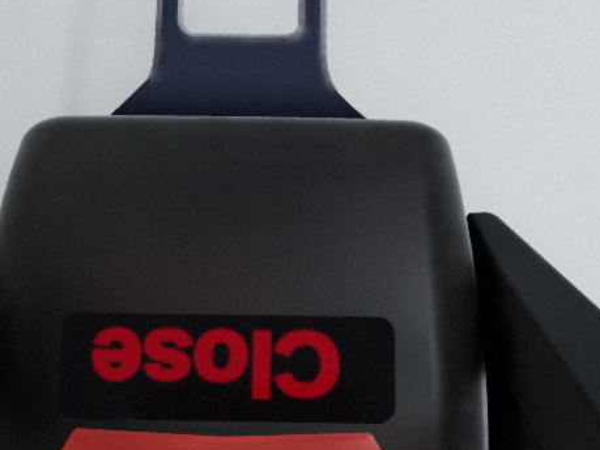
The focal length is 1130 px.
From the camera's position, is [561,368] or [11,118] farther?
[11,118]

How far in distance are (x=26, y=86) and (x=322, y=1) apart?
0.082 meters

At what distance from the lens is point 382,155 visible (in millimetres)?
113

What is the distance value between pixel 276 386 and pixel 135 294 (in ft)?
0.050

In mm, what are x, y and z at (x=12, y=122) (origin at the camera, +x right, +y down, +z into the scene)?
(-49, -18, 193)

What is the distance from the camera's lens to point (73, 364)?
10.2 centimetres

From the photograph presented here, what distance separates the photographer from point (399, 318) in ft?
0.340

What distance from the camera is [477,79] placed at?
0.199 m

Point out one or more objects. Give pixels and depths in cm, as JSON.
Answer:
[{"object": "black buckle tongue clip", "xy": [301, 289], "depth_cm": 10.4}]

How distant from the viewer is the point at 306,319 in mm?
103

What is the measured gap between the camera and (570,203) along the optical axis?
19.3 cm

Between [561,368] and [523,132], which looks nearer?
[561,368]

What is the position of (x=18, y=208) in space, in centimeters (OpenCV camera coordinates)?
(-2.7, -0.2, 10.9)

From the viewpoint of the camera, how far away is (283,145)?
0.113 meters

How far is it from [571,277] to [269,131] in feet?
0.298

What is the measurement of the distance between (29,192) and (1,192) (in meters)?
0.084

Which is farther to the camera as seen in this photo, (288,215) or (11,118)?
(11,118)

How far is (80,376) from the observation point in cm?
10.2
